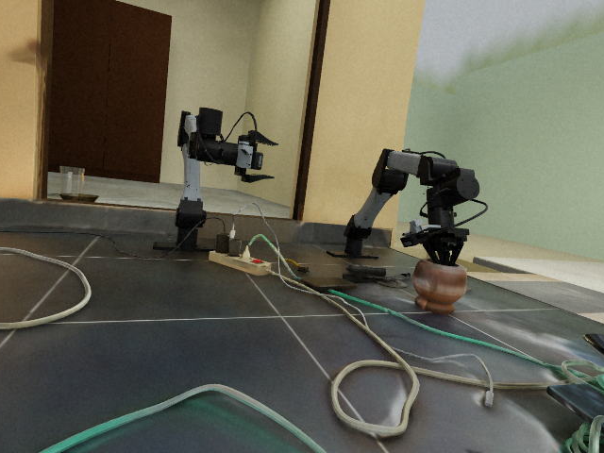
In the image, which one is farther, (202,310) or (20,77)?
(20,77)

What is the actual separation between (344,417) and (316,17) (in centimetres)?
155.4

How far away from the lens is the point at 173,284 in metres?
0.737

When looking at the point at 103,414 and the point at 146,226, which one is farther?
the point at 146,226

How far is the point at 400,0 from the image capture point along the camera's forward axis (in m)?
1.524

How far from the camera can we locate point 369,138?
5.172ft

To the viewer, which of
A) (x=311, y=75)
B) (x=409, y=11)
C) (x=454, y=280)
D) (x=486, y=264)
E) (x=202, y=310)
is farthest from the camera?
(x=486, y=264)

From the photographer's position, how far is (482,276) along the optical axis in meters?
1.790

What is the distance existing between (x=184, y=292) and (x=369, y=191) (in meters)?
1.120

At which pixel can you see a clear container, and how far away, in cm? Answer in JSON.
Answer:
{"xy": [73, 181], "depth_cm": 133.7}

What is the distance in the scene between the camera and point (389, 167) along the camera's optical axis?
3.393 ft

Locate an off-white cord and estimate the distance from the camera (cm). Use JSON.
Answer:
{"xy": [26, 323], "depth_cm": 47.2}

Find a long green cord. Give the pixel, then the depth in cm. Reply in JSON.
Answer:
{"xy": [98, 429], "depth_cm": 30.7}

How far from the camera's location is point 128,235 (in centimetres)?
117.3

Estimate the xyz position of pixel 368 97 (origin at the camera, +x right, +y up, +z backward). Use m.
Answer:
(0.296, 0.576, -1.541)

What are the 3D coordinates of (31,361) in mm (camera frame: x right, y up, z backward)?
(-325, -162, -399)

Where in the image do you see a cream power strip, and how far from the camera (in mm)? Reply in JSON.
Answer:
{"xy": [243, 265], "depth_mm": 909}

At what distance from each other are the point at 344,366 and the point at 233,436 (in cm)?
20.7

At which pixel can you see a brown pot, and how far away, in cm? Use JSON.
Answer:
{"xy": [445, 286], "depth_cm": 75.7}

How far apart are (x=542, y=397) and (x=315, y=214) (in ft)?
3.681

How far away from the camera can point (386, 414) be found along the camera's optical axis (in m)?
0.398

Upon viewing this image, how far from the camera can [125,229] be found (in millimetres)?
1190
